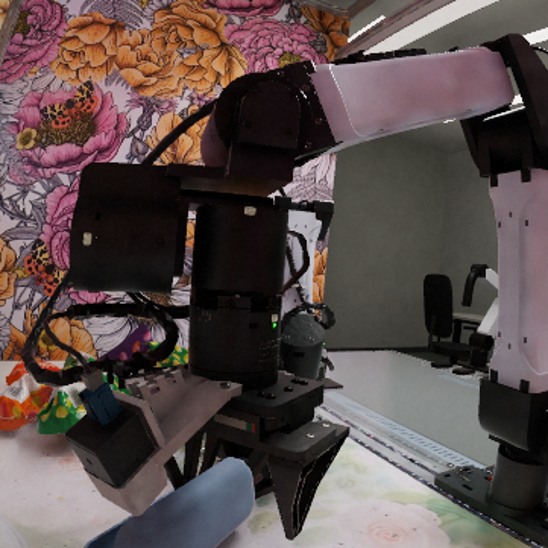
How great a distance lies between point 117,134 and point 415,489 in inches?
41.75

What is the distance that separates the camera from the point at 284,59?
4.022 ft

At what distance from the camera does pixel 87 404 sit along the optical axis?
167 mm

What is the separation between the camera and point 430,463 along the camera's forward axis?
19.22 inches

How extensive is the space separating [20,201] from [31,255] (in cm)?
14.3

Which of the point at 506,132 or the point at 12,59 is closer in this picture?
the point at 506,132

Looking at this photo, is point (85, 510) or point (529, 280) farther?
point (85, 510)

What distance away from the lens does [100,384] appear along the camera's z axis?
17.3 cm

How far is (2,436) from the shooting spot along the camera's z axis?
18.62 inches

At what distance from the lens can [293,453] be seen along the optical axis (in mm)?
198

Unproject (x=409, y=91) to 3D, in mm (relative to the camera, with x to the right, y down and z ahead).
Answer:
(88, -130, 267)

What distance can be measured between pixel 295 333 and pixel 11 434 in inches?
16.58

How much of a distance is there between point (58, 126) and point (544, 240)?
1111 millimetres

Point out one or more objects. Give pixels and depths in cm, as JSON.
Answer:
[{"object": "blue gray case", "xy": [140, 547], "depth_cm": 21.2}]

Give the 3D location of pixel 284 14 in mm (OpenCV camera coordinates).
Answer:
(-2, -850, 1216)

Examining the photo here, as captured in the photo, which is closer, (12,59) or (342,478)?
(342,478)

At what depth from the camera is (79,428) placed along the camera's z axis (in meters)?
0.173

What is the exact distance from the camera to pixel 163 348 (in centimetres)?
24.5
